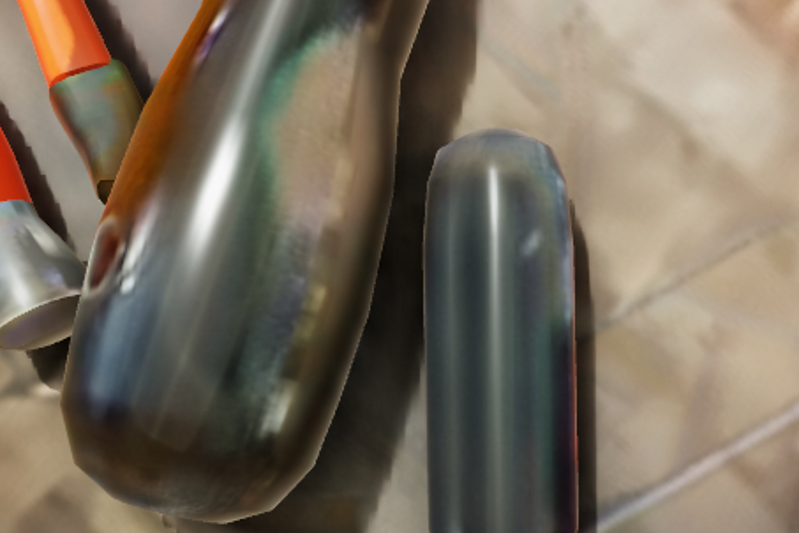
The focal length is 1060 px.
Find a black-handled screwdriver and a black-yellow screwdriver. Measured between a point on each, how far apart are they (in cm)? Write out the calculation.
Black-handled screwdriver: at (514, 417), depth ≈ 13.5 cm
Black-yellow screwdriver: at (290, 240), depth ≈ 12.4 cm
Gap in the image plane ≈ 3.3 cm
Depth gap = 13.5 − 12.4 = 1.1 cm
Straight-line distance = √(gap in the image plane² + depth gap²) = √(3.3² + 1.1²) = 3.5 cm
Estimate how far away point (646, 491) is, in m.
0.155
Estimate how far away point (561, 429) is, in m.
0.138
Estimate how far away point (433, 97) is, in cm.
15.7
